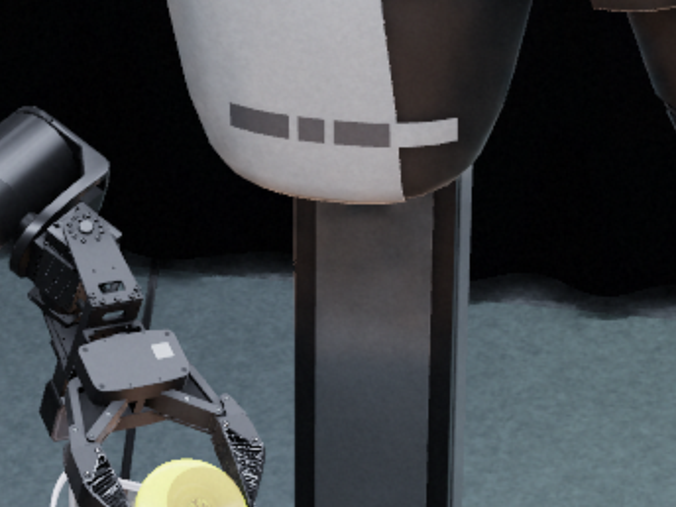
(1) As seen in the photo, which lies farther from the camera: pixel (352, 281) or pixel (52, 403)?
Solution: pixel (352, 281)
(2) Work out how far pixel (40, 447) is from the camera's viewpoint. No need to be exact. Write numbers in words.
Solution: fifteen feet
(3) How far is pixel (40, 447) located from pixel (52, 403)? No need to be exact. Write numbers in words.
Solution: five feet
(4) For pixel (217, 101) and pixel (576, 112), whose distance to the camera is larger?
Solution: pixel (576, 112)
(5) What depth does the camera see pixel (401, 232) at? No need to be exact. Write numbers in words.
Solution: eleven feet
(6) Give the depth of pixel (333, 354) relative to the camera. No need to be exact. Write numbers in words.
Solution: twelve feet
